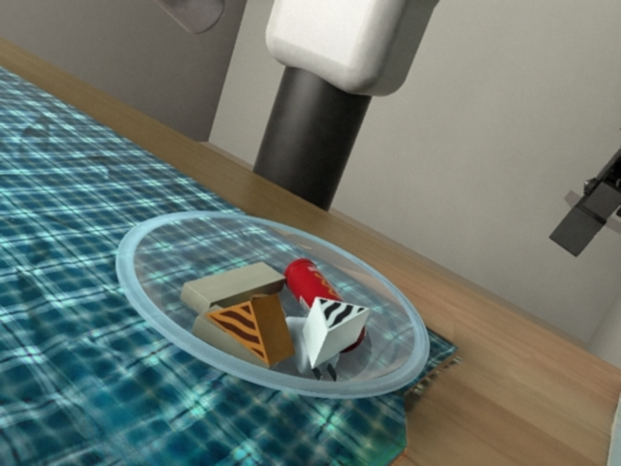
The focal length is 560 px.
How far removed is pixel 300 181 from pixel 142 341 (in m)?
0.460

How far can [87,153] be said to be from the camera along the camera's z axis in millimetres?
594

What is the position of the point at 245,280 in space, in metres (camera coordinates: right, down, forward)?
(-0.050, 0.036, 0.428)

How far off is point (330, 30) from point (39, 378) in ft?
1.772

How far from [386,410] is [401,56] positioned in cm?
50.2

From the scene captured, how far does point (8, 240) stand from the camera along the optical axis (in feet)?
1.295

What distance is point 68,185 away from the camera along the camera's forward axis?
0.509 m

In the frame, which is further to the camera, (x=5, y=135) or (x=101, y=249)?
(x=5, y=135)

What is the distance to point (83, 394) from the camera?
0.291 metres

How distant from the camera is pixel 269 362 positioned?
1.111 feet

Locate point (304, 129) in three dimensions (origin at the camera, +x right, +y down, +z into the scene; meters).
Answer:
(-0.008, -0.139, 0.750)

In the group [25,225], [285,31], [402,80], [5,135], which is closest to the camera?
[25,225]

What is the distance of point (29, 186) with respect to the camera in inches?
18.93

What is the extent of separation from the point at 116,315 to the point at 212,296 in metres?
0.064

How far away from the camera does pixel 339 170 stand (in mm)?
798

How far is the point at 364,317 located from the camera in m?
0.379

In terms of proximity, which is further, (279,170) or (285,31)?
(279,170)

